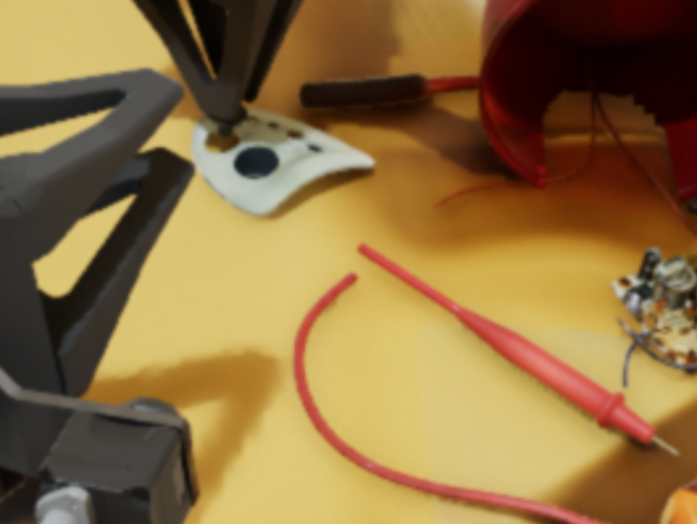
Report the depth value at the white plastic plate at 332,159. 71.1 cm.
If you measured from the camera, would the spot at 219,196 or the spot at 374,491 be closer? The spot at 374,491.
distance from camera to the spot at 295,506? 58.5 cm.
How far does the spot at 124,517 lie from the point of view of this shot? 38.1 cm.
